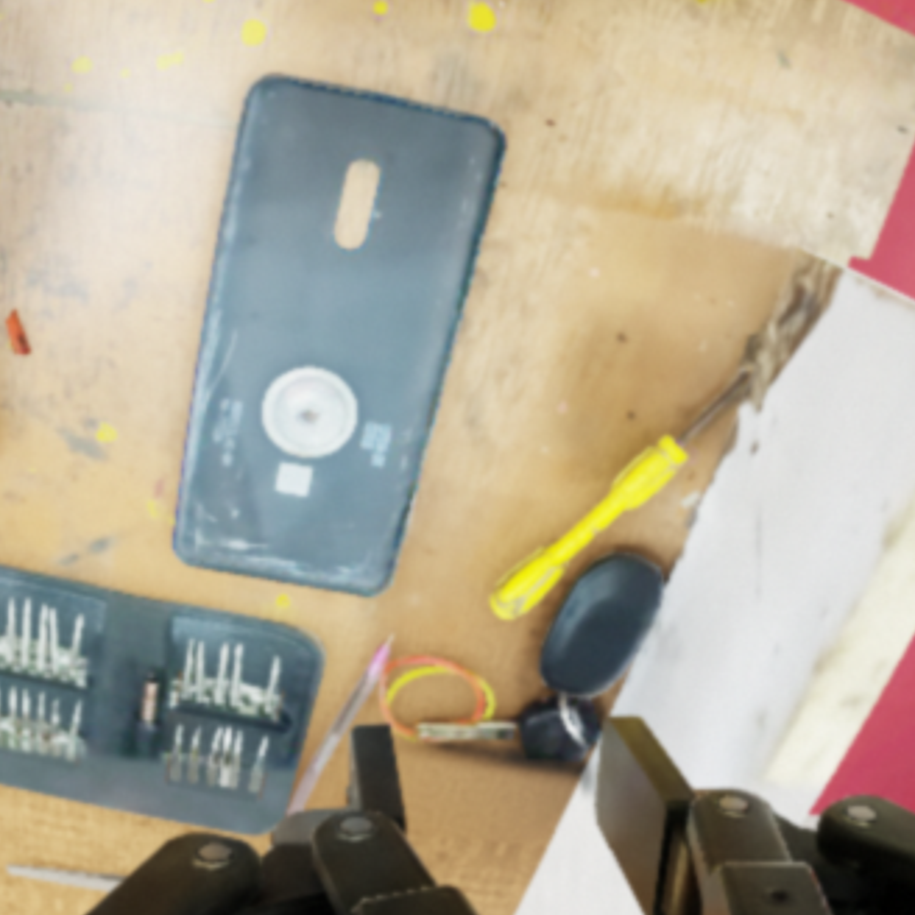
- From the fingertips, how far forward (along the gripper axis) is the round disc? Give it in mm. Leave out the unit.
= 146
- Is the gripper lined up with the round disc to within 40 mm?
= No.
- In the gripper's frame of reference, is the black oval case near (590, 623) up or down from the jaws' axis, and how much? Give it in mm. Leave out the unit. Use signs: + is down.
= 20
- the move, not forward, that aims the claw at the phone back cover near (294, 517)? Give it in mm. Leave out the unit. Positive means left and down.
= (42, -18)
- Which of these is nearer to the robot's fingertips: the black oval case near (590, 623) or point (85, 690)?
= black oval case near (590, 623)
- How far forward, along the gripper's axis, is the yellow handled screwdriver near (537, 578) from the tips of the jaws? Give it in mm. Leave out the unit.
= 155
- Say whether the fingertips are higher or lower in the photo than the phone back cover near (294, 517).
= Lower.
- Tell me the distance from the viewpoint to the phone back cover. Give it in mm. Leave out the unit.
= 317
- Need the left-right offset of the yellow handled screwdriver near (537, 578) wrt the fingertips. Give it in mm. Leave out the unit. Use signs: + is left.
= -41
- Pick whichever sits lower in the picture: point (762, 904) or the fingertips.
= Point (762, 904).
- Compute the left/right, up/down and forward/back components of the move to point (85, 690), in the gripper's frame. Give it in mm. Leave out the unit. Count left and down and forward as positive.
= (128, 51, 183)
